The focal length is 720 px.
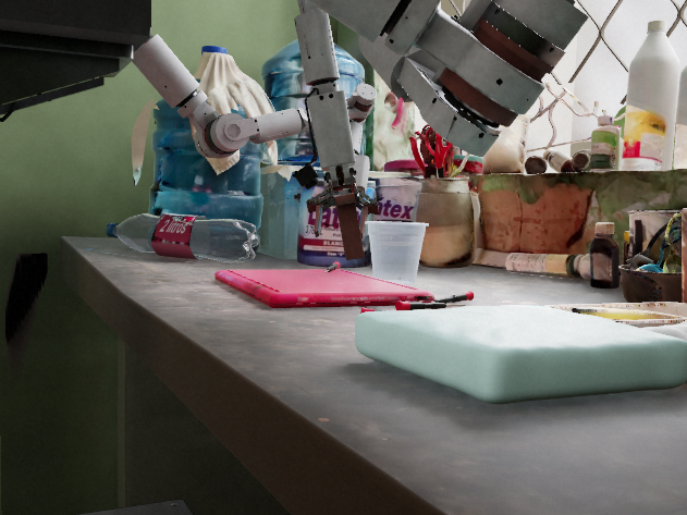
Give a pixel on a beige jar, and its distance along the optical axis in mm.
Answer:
[451, 241], 1574 mm

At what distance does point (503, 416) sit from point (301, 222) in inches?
46.65

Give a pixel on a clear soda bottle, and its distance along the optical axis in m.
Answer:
(240, 241), 1.492 m

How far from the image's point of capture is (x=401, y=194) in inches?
65.68

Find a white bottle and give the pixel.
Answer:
[655, 53]

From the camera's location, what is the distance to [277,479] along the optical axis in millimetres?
498

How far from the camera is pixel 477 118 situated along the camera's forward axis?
0.570 metres

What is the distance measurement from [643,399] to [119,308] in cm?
76.6

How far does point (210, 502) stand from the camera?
2.008 metres

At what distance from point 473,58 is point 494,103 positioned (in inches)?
1.50

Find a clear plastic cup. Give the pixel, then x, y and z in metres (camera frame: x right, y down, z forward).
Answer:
[392, 266], at (0.086, 0.016, 1.285)

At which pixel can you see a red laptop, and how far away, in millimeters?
(282,289), 1011 millimeters

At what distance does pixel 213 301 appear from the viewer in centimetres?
100.6

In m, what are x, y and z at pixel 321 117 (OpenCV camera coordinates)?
(-0.025, -0.157, 0.816)

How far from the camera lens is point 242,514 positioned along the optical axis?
205.4 cm

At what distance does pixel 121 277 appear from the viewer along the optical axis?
1225 mm

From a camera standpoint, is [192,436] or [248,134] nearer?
[248,134]

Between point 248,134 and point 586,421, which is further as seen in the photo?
point 248,134

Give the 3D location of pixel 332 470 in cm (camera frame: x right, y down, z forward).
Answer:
(-0.6, 12.5, 42.0)

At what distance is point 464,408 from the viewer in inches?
19.79

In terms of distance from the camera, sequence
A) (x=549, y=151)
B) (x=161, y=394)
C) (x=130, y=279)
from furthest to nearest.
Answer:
1. (x=161, y=394)
2. (x=549, y=151)
3. (x=130, y=279)

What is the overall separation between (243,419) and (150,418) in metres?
1.453
